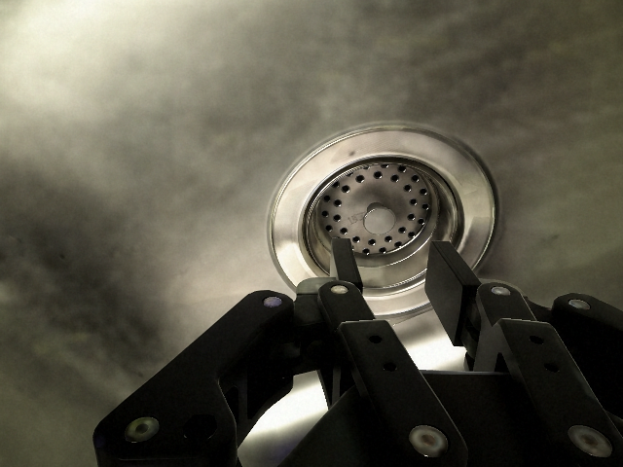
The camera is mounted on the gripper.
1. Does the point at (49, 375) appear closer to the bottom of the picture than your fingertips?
yes
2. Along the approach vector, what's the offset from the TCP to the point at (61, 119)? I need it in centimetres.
5.6 cm
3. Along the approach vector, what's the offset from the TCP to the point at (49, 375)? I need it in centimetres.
5.3 cm
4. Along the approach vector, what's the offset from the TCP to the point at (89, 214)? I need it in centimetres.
6.5 cm
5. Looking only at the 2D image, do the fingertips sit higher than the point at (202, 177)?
no
